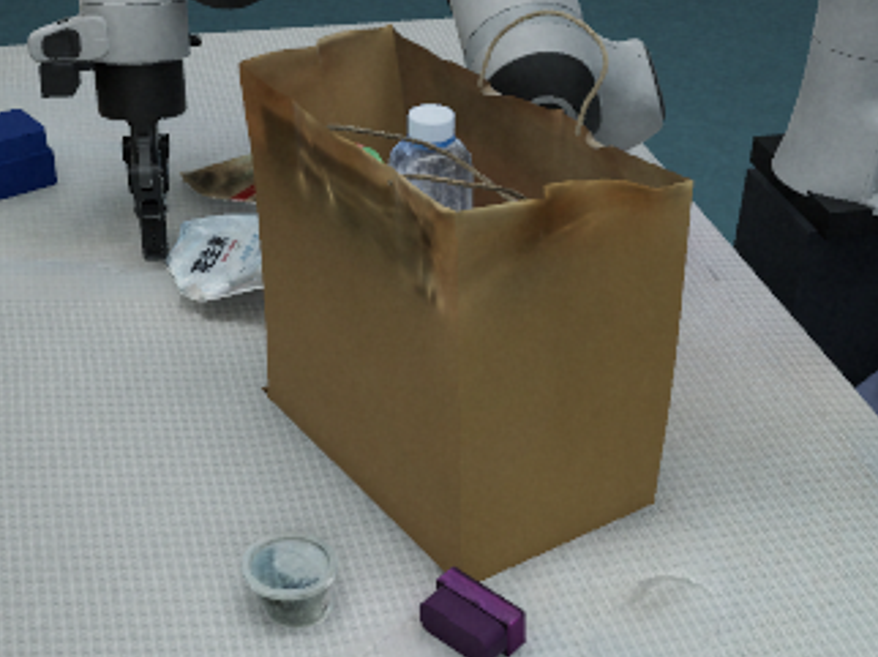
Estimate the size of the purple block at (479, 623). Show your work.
Physical size ~ 6.4 cm
Edges: (434, 593), (518, 649)
Size in the image = sqrt((518 - 434)**2 + (649 - 593)**2) = 101 px
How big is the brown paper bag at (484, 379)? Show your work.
Physical size ~ 35.0 cm
Edges: (460, 65), (499, 571)
Size in the image = sqrt((499 - 460)**2 + (571 - 65)**2) = 508 px
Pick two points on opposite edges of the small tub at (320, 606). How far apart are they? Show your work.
Physical size ~ 4.4 cm
Edges: (267, 613), (335, 603)
Size in the image = sqrt((335 - 267)**2 + (613 - 603)**2) = 69 px
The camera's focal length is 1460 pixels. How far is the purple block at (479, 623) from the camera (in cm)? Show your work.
Depth = focal length * physical size / size in the image = 1460 * 6.4 / 101 = 92.5 cm
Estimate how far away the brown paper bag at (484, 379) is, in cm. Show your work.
Depth = focal length * physical size / size in the image = 1460 * 35.0 / 508 = 100.6 cm
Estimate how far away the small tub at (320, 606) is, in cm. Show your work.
Depth = focal length * physical size / size in the image = 1460 * 4.4 / 69 = 93.1 cm
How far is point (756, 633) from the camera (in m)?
0.952
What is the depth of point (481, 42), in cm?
107.7
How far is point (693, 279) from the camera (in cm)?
131.9
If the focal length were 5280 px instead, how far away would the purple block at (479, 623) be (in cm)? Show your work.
Depth = focal length * physical size / size in the image = 5280 * 6.4 / 101 = 334.6 cm
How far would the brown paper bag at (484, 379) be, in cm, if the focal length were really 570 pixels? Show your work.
Depth = focal length * physical size / size in the image = 570 * 35.0 / 508 = 39.3 cm
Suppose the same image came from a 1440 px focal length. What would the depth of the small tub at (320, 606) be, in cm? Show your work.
Depth = focal length * physical size / size in the image = 1440 * 4.4 / 69 = 91.8 cm
